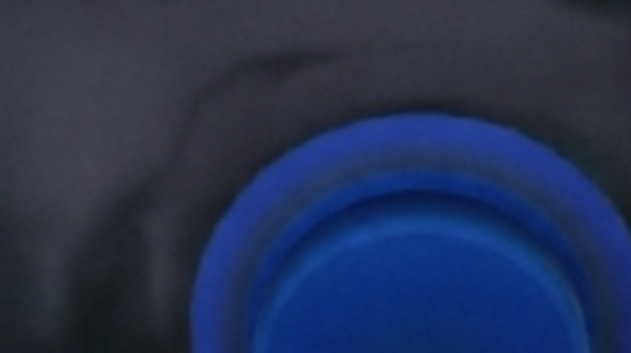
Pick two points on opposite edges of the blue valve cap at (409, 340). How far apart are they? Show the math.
Physical span ≈ 3.6 cm
Opposite edges: (253, 340), (586, 340)
Apparent span = 586 - 253 = 333 px
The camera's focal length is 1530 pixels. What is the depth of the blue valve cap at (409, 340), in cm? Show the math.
Depth = focal length × physical span / apparent span = 1530 × 3.6 / 333 = 16.5 cm
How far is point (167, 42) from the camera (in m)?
0.161
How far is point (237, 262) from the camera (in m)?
0.172
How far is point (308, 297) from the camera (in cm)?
16.2
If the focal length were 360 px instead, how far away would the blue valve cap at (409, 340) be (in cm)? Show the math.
Depth = focal length × physical span / apparent span = 360 × 3.6 / 333 = 3.9 cm
